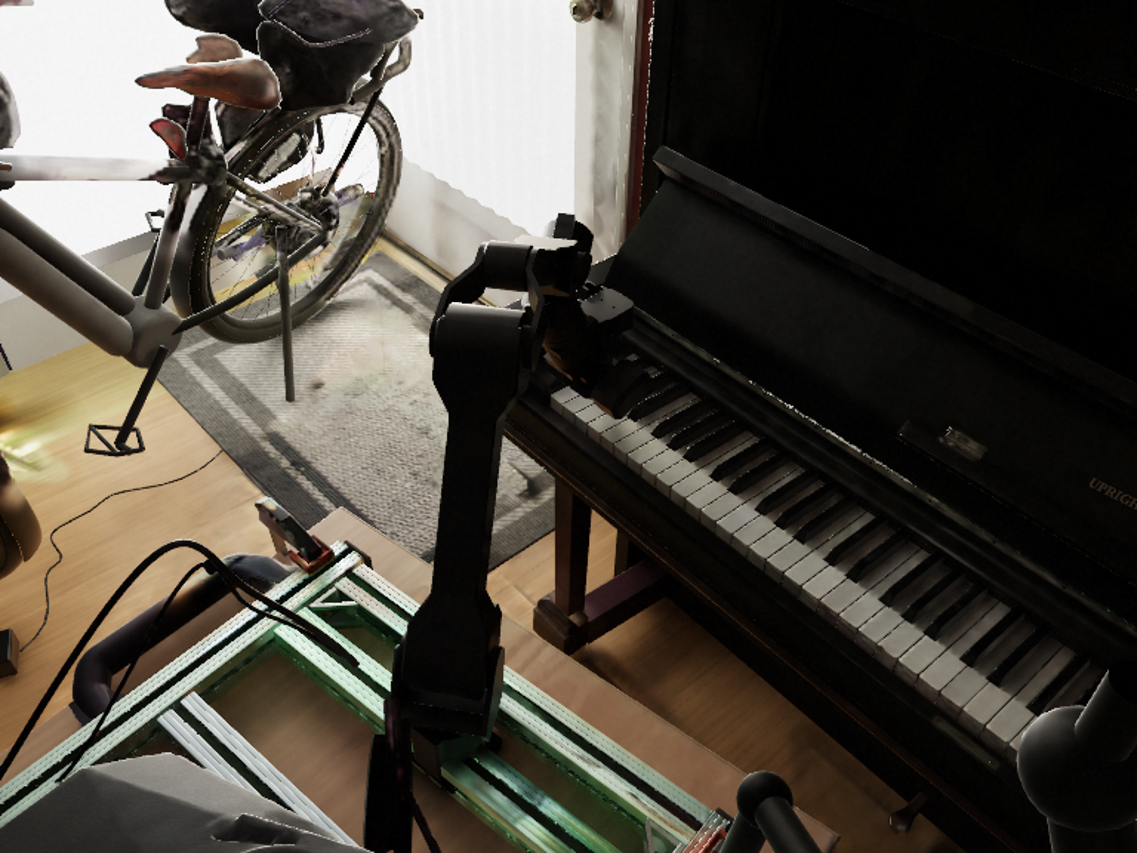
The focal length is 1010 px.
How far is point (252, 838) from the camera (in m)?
0.659
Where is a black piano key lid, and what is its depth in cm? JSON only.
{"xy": [948, 390], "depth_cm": 105.8}
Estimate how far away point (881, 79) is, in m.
1.067
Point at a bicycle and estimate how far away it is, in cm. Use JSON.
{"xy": [265, 132], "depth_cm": 205.6}
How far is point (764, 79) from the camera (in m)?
1.178
